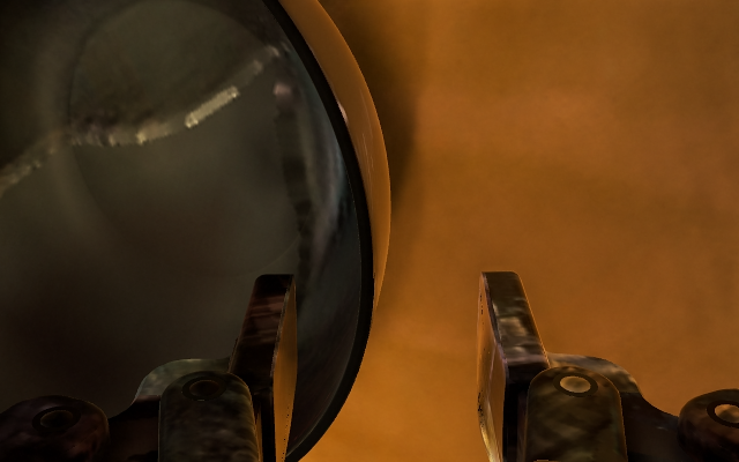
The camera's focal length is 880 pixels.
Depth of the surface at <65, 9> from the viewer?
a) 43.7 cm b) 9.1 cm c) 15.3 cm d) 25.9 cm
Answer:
d)
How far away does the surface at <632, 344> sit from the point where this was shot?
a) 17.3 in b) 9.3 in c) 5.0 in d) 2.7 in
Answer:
b)
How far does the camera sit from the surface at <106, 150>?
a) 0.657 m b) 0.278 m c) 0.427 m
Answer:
b)
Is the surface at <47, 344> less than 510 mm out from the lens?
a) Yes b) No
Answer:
a)
